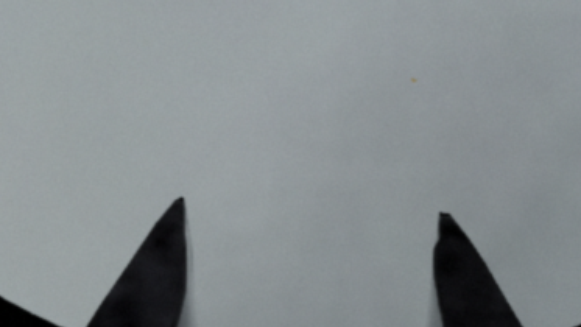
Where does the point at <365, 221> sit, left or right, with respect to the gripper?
right
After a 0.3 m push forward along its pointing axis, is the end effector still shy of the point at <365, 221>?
no
